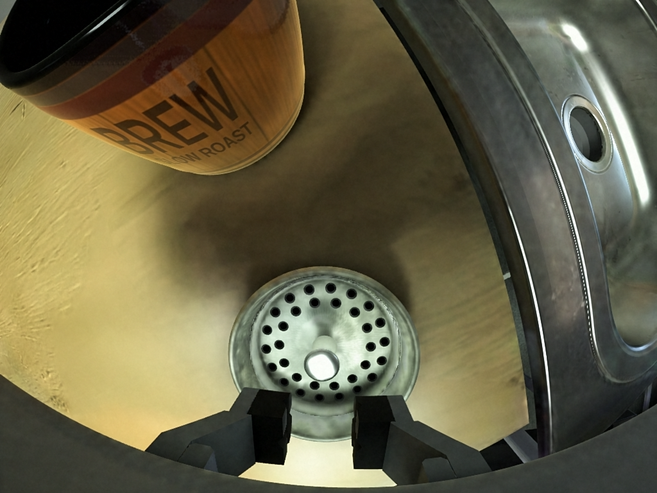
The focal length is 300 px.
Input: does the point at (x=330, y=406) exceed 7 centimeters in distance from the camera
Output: yes
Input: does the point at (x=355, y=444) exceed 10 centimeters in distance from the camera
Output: no
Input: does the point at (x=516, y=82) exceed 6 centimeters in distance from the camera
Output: yes
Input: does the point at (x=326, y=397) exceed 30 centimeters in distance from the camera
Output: no
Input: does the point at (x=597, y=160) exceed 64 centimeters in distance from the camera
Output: no
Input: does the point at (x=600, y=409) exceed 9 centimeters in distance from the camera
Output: yes
